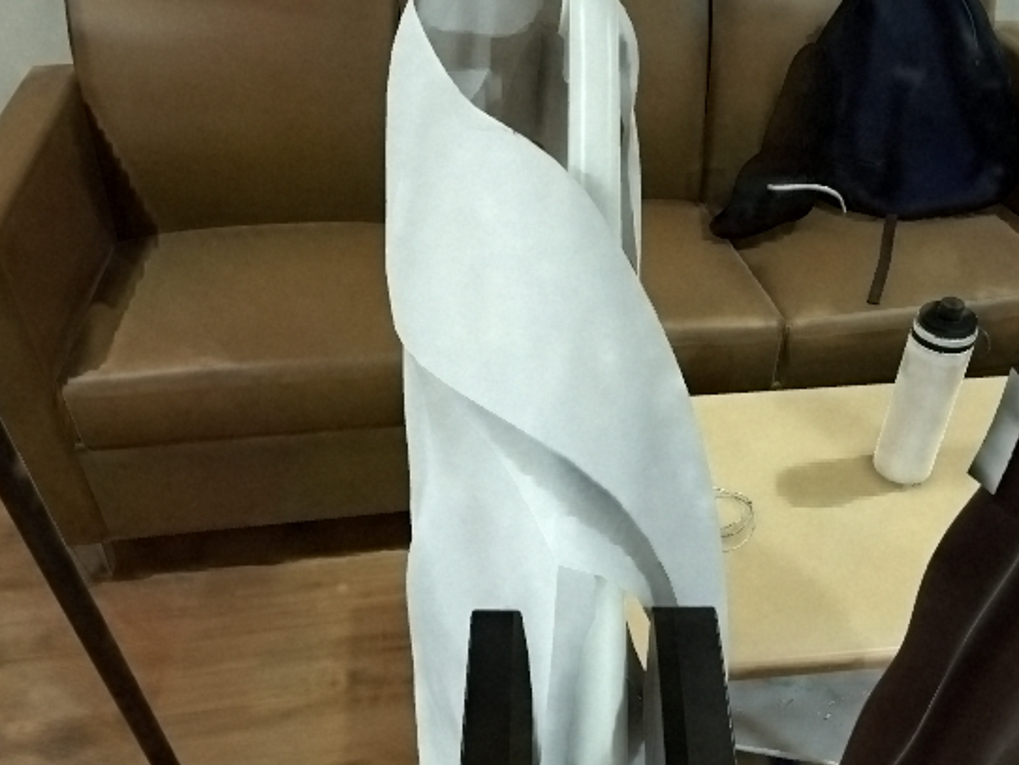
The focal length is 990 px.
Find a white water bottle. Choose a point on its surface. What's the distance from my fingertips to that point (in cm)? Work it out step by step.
Where the fingertips would meet: pixel (592, 655), depth ≈ 12.2 cm
White water bottle: pixel (924, 401), depth ≈ 124.6 cm
Forward = object depth − fingertip depth = 124.6 − 12.2 = 112.4 cm
Right of the fingertips ≈ 45.9 cm
Down from the fingertips ≈ -8.8 cm
Straight-line distance = √(forward² + right² + down²) = √(112.4² + 45.9² + (-8.8)²) = 121.7 cm
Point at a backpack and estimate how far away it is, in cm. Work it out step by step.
Location: (942, 140)
Edge pixels: (782, 85), (1005, 198)
Apparent size = √((1005 − 782)² + (198 − 85)²) = 250 px
True size ≈ 49.3 cm
Depth = focal length × true size ÷ apparent size = 990 × 49.3 ÷ 250 = 195.2 cm
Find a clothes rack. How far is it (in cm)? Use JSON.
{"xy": [55, 562], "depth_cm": 59.8}
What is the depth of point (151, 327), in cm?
161.7
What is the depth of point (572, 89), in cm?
13.9
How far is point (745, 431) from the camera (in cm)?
142.4
